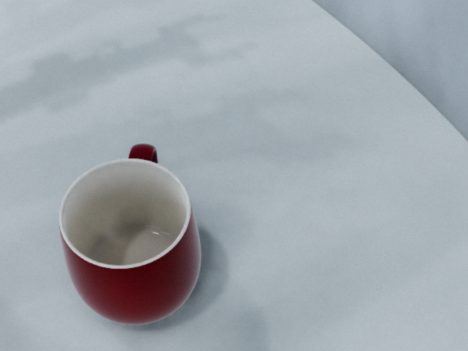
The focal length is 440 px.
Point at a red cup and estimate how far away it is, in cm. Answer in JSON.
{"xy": [107, 217], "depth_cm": 32.2}
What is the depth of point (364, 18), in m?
0.501
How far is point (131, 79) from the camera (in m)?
0.445
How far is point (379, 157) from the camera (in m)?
0.390
